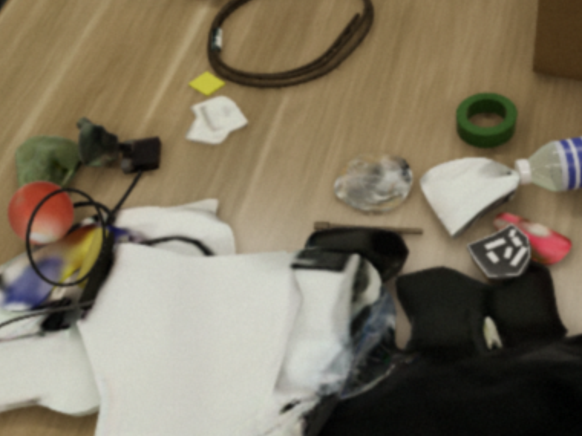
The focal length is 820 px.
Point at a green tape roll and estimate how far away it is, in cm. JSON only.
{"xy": [474, 133], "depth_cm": 90.1}
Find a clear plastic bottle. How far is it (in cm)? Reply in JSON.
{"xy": [552, 173], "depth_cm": 82.1}
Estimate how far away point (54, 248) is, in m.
0.929
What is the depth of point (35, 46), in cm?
118.7
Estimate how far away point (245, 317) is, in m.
0.777
